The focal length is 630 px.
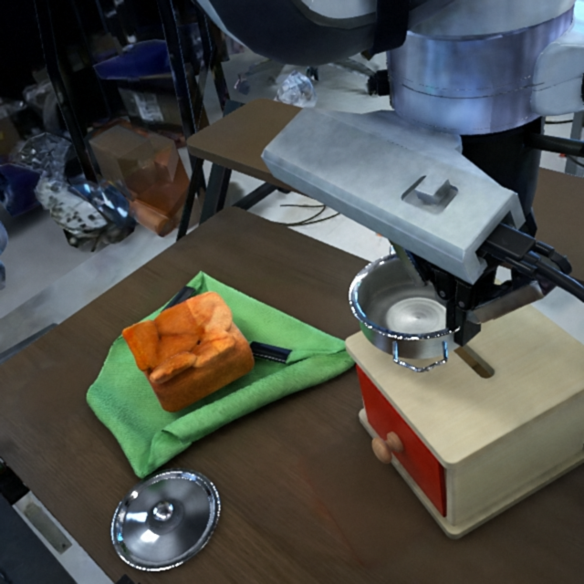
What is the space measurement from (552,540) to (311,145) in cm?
37.4

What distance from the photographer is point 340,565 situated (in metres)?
0.51

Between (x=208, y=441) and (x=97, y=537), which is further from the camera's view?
(x=208, y=441)

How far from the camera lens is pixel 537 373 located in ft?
1.57

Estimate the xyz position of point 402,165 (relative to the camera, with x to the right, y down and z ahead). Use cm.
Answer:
(5.0, -5.7, 28.5)

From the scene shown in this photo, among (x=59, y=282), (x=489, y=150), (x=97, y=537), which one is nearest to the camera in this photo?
(x=489, y=150)

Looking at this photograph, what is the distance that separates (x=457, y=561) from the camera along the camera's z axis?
493 mm

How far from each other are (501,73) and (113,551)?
48.5 centimetres

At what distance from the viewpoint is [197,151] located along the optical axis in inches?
32.16

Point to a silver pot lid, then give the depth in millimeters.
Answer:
[175,523], 554 millimeters

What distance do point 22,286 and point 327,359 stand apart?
5.562ft

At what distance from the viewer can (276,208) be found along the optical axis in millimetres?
2178

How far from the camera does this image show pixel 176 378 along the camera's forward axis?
62.3cm

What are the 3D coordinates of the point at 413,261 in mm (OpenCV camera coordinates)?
(82, -21, 425)

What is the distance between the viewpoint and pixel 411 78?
0.30 meters

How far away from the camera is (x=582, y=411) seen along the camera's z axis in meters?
0.49

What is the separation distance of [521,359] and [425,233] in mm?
272

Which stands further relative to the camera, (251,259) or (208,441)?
(251,259)

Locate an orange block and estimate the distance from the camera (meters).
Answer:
(208, 352), 0.623 meters
